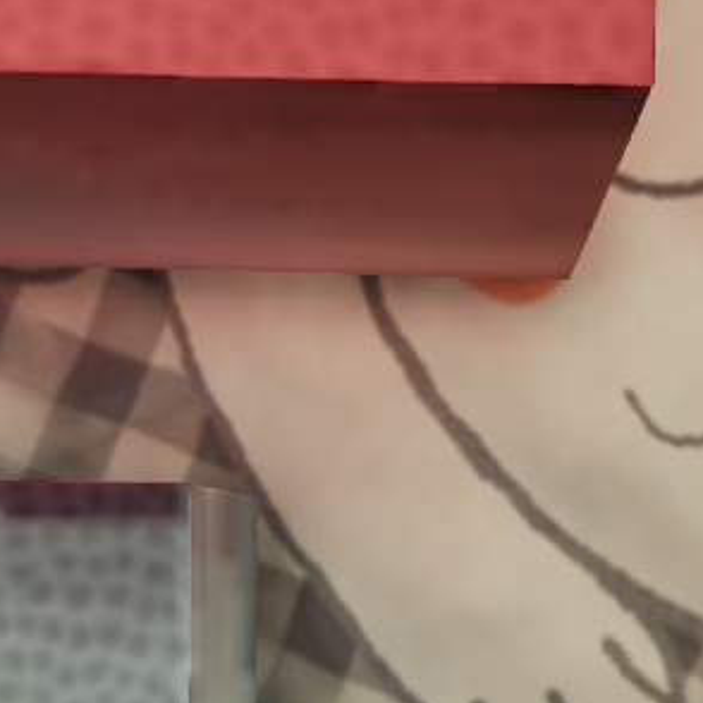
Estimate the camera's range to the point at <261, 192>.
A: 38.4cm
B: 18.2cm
B
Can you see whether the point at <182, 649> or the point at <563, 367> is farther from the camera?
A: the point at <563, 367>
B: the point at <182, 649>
A
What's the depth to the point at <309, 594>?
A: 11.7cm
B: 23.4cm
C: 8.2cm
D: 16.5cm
B
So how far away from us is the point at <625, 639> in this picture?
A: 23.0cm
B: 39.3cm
A
